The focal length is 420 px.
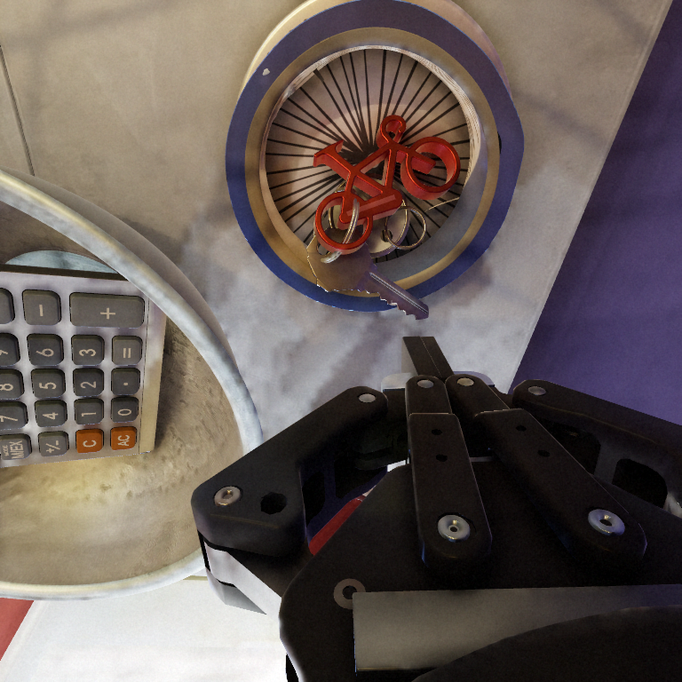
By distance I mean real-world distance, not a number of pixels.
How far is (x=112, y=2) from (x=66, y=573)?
0.231 meters

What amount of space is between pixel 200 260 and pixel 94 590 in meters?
0.155

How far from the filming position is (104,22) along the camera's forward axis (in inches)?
5.50

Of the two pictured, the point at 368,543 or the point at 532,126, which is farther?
the point at 532,126

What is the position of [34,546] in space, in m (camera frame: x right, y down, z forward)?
(-0.146, 0.098, 0.201)

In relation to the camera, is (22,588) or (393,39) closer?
(393,39)

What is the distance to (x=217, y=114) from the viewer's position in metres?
0.155

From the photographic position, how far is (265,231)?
0.145 metres

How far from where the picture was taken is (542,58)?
0.482 feet

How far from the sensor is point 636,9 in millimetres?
140

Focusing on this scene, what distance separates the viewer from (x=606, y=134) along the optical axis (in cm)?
16.0

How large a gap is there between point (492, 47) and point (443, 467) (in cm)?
13.7

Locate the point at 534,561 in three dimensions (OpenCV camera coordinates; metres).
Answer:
(0.033, 0.037, 0.071)

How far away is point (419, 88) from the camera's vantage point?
0.144 m

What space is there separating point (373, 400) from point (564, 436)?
0.182ft

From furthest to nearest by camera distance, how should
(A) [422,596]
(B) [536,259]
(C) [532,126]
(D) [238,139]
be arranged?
(B) [536,259]
(C) [532,126]
(D) [238,139]
(A) [422,596]

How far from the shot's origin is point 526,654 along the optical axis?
3.7 centimetres
